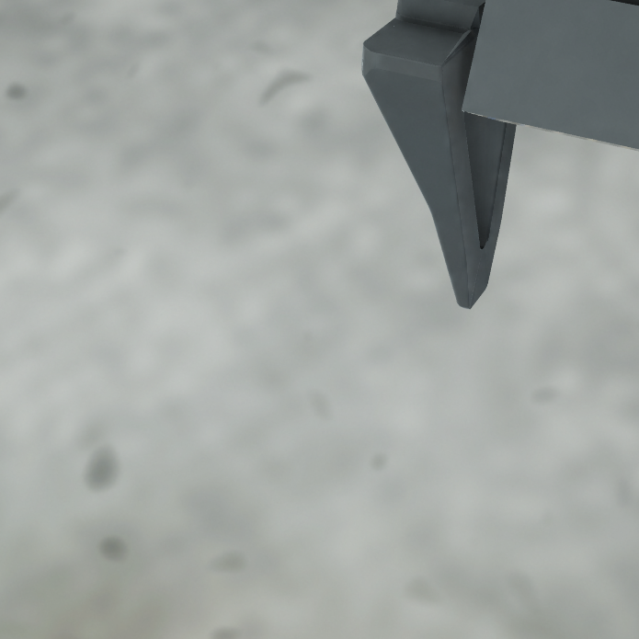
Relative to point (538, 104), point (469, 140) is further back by 13.5cm.
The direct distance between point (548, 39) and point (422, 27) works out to 10.4cm.
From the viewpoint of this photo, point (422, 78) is 33.9cm away.
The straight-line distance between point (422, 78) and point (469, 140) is 5.5cm.
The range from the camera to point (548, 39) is 25.5cm.
